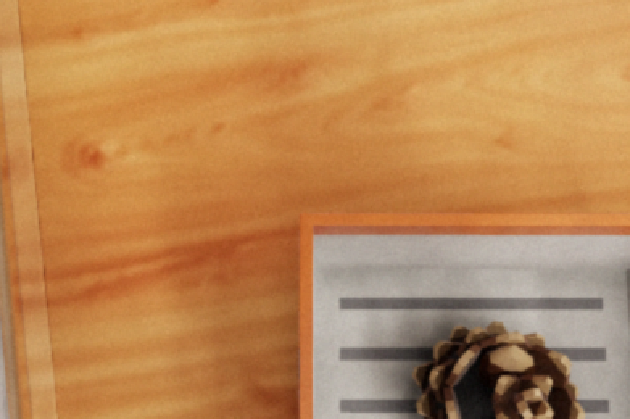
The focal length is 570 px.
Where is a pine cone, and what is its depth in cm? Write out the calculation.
Pixel: (451, 400)
Endpoints: (417, 411), (576, 386)
Size in the image = √((576 - 417)² + (411 - 386)²) = 161 px
Real size ≈ 4.2 cm
Distance from the camera = focal length · real size / size in the image = 570 · 4.2 / 161 = 14.9 cm
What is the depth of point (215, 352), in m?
0.222
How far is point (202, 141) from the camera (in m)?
0.233
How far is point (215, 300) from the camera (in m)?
0.225
